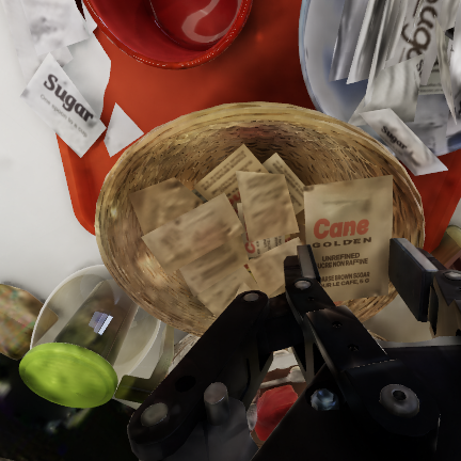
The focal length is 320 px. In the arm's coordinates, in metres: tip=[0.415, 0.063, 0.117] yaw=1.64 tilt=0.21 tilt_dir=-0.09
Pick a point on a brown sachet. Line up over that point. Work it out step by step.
Brown sachet: pixel (170, 245)
Going straight down, the gripper lands at: (315, 165)
Offset right in the picture: about -0.122 m
Offset up in the picture: about -0.040 m
Picture right, in the arm's axes = (cos(yaw), sin(yaw)) = (cos(1.64), sin(1.64)) = (-0.069, 0.998)
Picture up, in the arm's axes = (-sin(yaw), cos(yaw)) = (-0.998, -0.069)
Move = offset right * picture right + offset up * picture up = -0.122 * (-0.069, 0.998) + (-0.040) * (-0.998, -0.069) = (0.048, -0.119) m
Goal = tip + move = (0.415, 0.063) + (0.048, -0.119) = (0.463, -0.056) m
Distance to move = sqrt(0.048^2 + (-0.119)^2) = 0.128 m
Already lined up (within 0.02 m)? 0.128 >= 0.02, so no
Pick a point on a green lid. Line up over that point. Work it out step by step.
Green lid: pixel (84, 385)
Going straight down, the gripper lands at: (315, 165)
Offset right in the picture: about -0.213 m
Offset up in the picture: about -0.153 m
Picture right, in the arm's axes = (cos(yaw), sin(yaw)) = (cos(1.64), sin(1.64)) = (-0.069, 0.998)
Picture up, in the arm's axes = (-sin(yaw), cos(yaw)) = (-0.998, -0.069)
Move = offset right * picture right + offset up * picture up = -0.213 * (-0.069, 0.998) + (-0.153) * (-0.998, -0.069) = (0.167, -0.202) m
Goal = tip + move = (0.415, 0.063) + (0.167, -0.202) = (0.582, -0.139) m
Distance to move = sqrt(0.167^2 + (-0.202)^2) = 0.262 m
Already lined up (within 0.02 m)? 0.262 >= 0.02, so no
